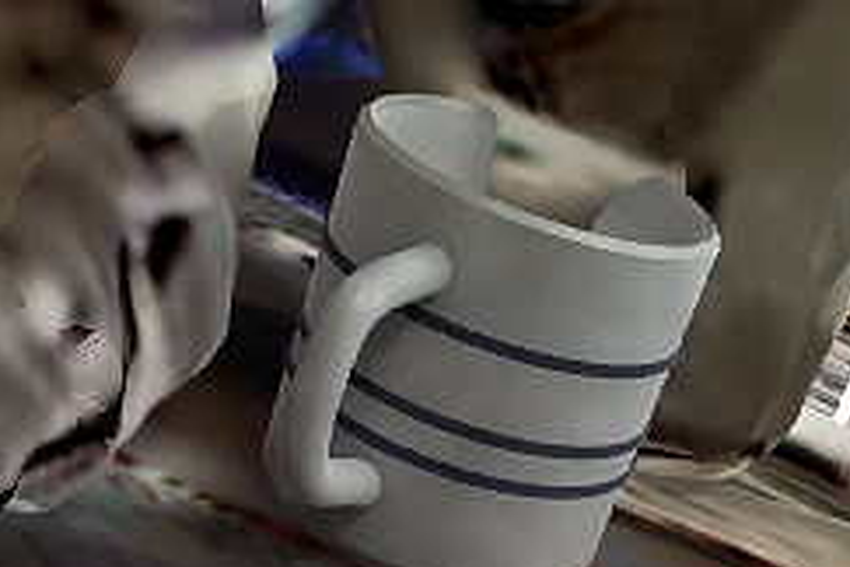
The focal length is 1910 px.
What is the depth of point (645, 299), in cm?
40.2
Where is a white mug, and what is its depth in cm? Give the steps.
Location: (505, 460)
Opposite edges: (304, 291), (650, 420)
Apparent size = √((650 − 304)² + (420 − 291)²) = 369 px
Real size ≈ 8.1 cm
Depth = focal length × real size ÷ apparent size = 1910 × 8.1 ÷ 369 = 41.9 cm
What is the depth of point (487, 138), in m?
0.45
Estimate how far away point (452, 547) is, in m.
0.42
